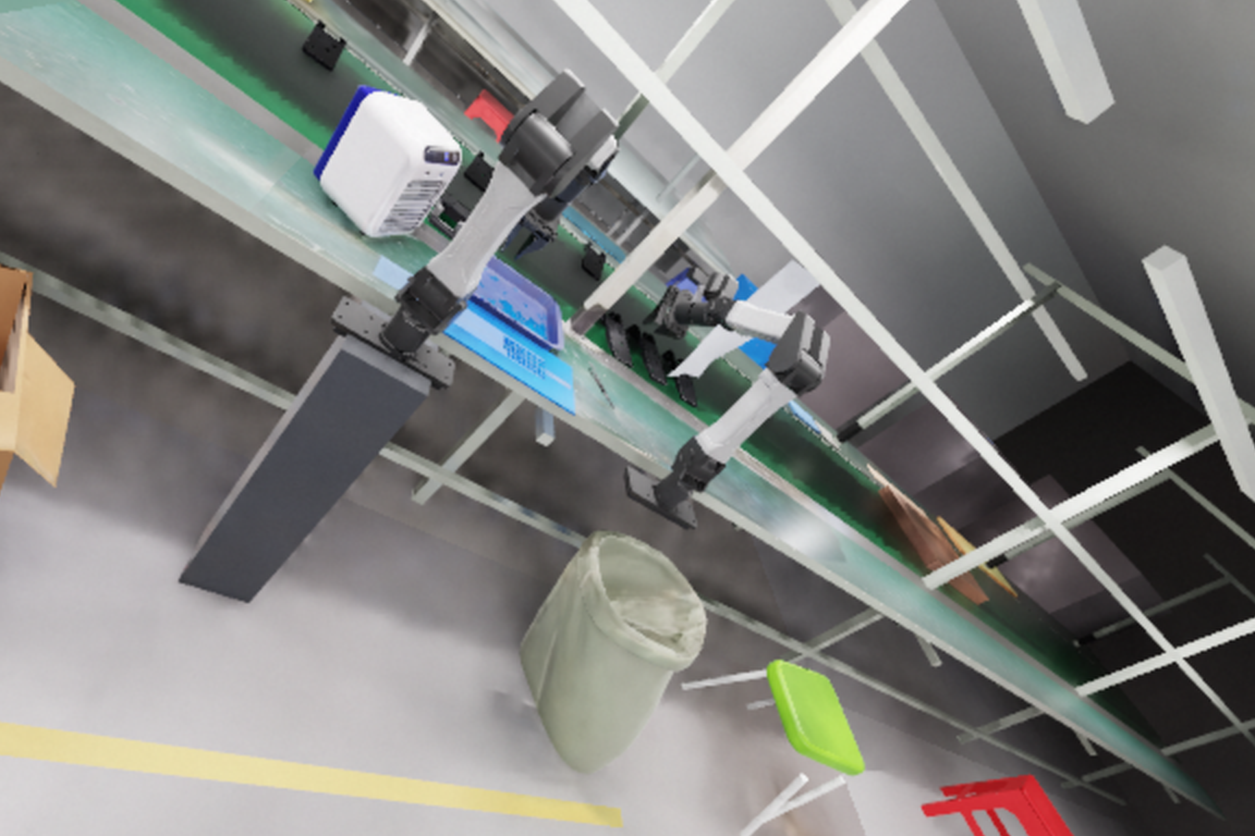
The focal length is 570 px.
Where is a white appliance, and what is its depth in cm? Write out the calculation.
Position in the image: (378, 188)
Edge pixels: (354, 221), (421, 104)
Size in pixels = √((421 - 354)² + (221 - 104)²) = 135 px
Physical size ≈ 23.8 cm
Distance from the camera = focal length × physical size / size in pixels = 570 × 23.8 / 135 = 100.5 cm
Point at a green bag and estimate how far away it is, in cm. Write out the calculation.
Position in the image: (619, 588)
Edge pixels: (545, 729), (668, 559)
Size in pixels = √((668 - 545)² + (729 - 559)²) = 210 px
Physical size ≈ 55.8 cm
Distance from the camera = focal length × physical size / size in pixels = 570 × 55.8 / 210 = 151.5 cm
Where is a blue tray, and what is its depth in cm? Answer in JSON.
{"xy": [517, 286], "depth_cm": 134.7}
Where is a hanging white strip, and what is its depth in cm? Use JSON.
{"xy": [792, 279], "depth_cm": 137.6}
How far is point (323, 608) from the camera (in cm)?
132.5
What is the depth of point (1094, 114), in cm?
99.8
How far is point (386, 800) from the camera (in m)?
1.165
